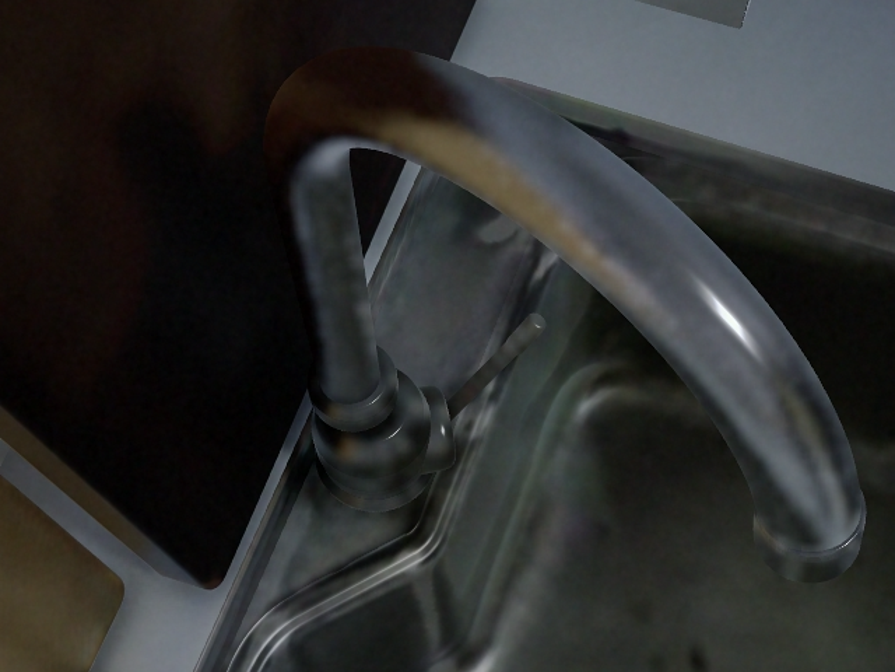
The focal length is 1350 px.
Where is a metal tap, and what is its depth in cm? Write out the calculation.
Pixel: (397, 420)
Opposite edges: (314, 444), (447, 411)
Size in the image = sqrt((447 - 314)**2 + (444 - 411)**2) = 137 px
Physical size ~ 5.4 cm
Depth = focal length * physical size / size in the image = 1350 * 5.4 / 137 = 53.2 cm
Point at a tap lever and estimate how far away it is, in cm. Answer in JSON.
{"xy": [529, 326], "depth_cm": 50.5}
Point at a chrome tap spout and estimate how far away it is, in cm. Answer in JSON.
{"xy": [797, 487], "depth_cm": 27.6}
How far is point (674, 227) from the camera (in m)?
0.26
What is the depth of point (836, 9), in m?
0.63
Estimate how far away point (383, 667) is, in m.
0.63
